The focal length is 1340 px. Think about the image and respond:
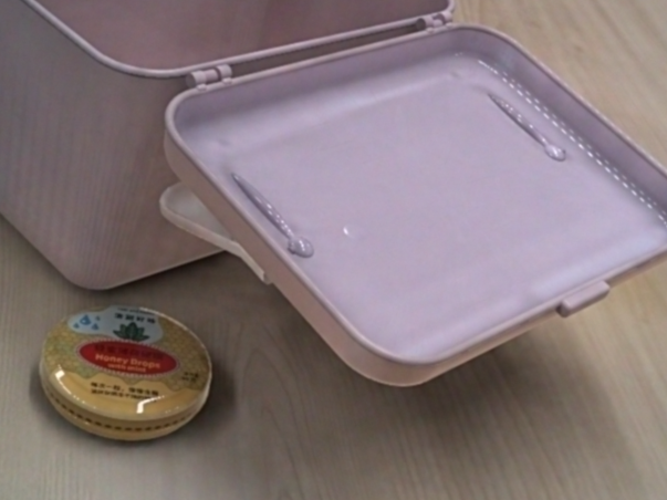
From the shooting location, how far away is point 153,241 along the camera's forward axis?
24.31 inches

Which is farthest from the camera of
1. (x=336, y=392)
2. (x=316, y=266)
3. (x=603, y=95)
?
(x=603, y=95)

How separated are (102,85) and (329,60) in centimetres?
10.6

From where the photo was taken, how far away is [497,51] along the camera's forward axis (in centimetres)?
66.7

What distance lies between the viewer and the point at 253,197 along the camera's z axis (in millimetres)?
534

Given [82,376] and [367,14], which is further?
[367,14]

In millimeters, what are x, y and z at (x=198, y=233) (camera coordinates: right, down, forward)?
(-54, -6, 533)

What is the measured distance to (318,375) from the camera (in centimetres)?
60.9

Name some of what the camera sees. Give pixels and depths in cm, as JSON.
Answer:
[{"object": "round gold candy tin", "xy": [145, 355], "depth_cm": 56.1}, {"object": "pink storage box", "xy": [389, 204], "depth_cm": 56.3}]

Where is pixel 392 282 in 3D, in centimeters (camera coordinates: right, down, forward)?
(2.3, 1.3, 52.7)

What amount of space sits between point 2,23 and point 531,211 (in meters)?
0.25

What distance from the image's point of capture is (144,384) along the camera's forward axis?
0.55m

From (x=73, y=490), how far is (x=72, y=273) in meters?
0.13

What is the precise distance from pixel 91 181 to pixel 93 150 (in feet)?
0.05

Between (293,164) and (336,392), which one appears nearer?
(293,164)

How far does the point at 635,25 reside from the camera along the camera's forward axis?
1038mm

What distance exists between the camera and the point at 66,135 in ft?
1.92

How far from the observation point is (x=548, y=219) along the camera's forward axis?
591 millimetres
